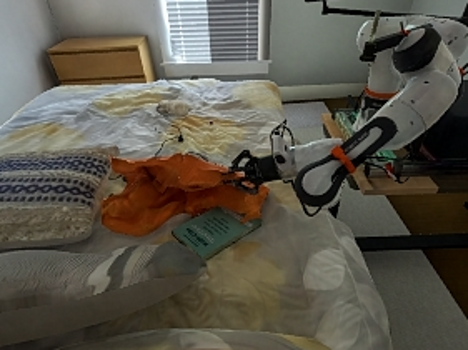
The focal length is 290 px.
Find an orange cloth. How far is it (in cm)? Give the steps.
Pixel: (144, 214)
Endpoints: (110, 196), (267, 192)
Size in pixels = sqrt((267 - 110)^2 + (196 - 192)^2) = 157 px
Real size ≈ 51.9 cm
Depth = focal length * real size / size in pixels = 290 * 51.9 / 157 = 95.9 cm
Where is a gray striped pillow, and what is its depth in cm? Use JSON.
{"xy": [24, 305], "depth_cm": 48.3}
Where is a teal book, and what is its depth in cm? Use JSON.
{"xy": [199, 237], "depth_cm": 87.1}
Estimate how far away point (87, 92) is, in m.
1.884
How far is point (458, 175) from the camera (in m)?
1.027
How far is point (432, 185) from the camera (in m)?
0.989
